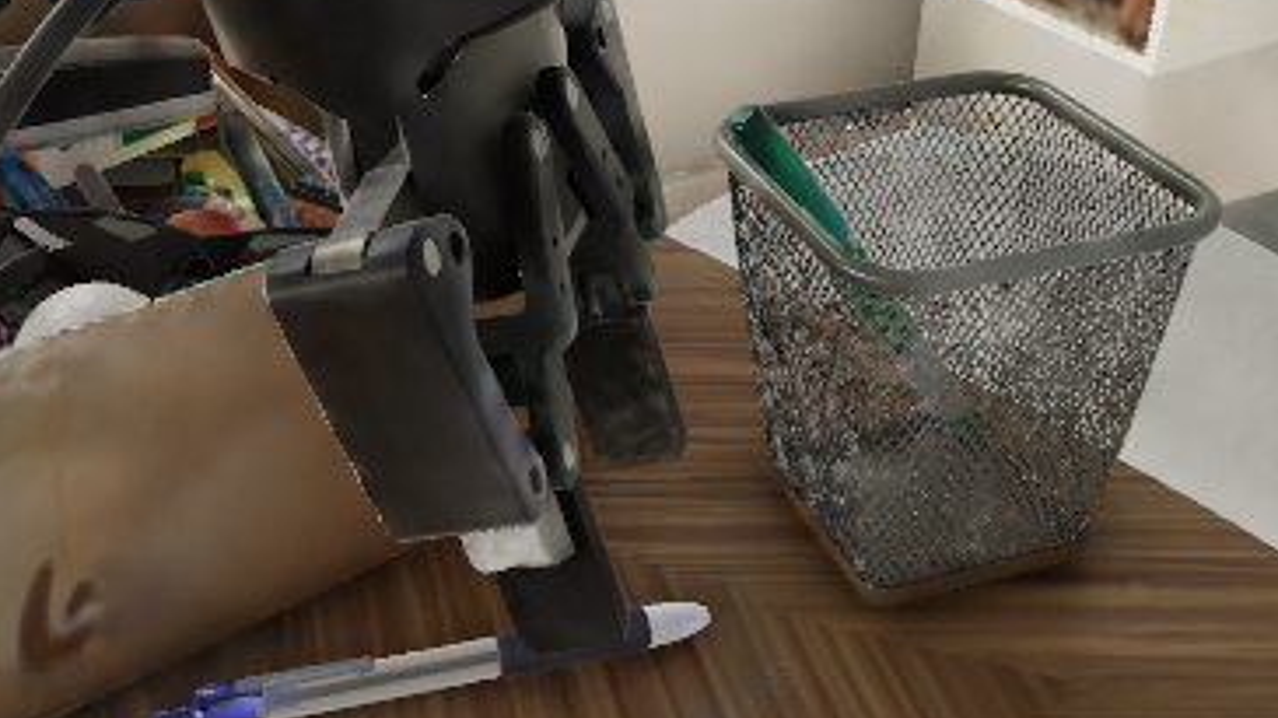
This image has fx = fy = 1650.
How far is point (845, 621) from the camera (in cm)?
43.1
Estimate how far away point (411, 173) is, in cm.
28.0
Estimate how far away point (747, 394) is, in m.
0.53
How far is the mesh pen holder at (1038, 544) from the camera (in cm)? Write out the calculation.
Real span ≈ 13.6 cm
Edges: (949, 74), (1034, 566)
Span in the image = √((1034 − 949)² + (566 − 74)²) = 499 px
Depth = focal length × real span ÷ span in the image = 1650 × 13.6 ÷ 499 = 45.0 cm
